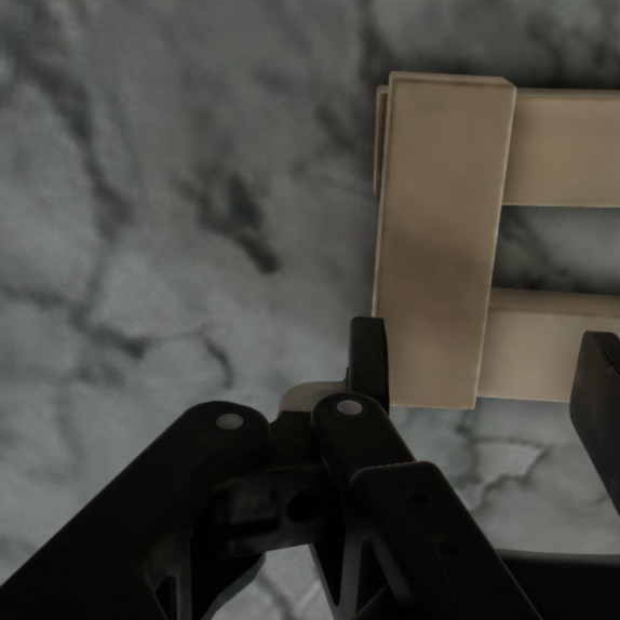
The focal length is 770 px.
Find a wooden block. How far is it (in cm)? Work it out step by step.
Position in the image: (449, 186)
Endpoints: (429, 407), (453, 74)
Size in the image = √((453 - 429)² + (407 - 74)²) = 334 px
True size ≈ 7.6 cm
Depth = focal length × true size / size in the image = 770 × 7.6 / 334 = 17.5 cm
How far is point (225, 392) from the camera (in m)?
0.215
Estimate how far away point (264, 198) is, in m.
0.195
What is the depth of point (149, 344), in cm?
20.9
